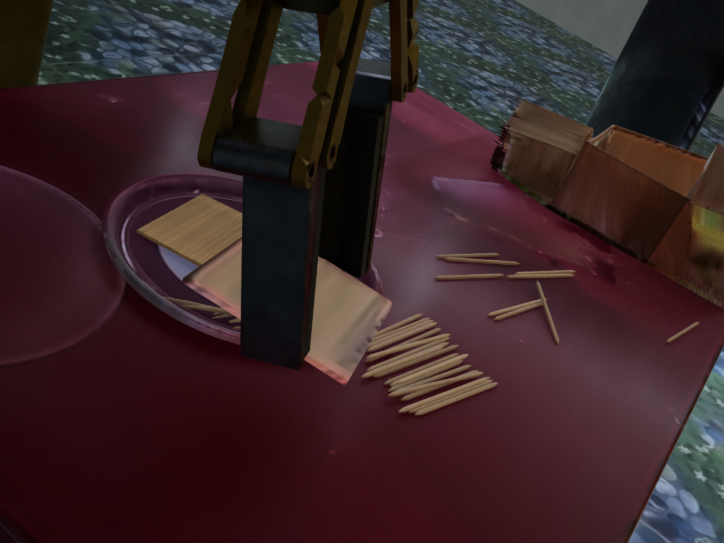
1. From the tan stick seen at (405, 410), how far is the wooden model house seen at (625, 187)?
approximately 13.6in
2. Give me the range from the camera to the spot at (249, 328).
approximately 10.7in
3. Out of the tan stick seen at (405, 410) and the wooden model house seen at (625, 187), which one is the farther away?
the wooden model house
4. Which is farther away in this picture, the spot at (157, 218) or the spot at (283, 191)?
the spot at (157, 218)
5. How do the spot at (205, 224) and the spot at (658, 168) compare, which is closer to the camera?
the spot at (205, 224)
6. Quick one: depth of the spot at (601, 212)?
approximately 25.6in
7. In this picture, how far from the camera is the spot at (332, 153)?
approximately 9.5in
